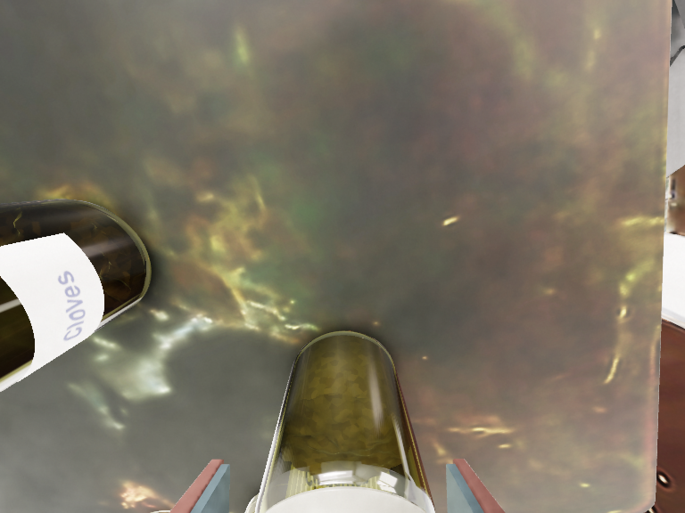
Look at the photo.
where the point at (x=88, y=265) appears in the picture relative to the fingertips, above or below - Above.
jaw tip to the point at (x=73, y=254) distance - 0.150 meters.
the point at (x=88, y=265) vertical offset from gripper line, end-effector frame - Up 0.081 meters.
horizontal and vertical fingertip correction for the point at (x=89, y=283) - Left 0.119 meters, then up 0.073 meters.
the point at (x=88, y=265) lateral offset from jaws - Left 0.120 meters.
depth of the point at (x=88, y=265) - 0.119 meters.
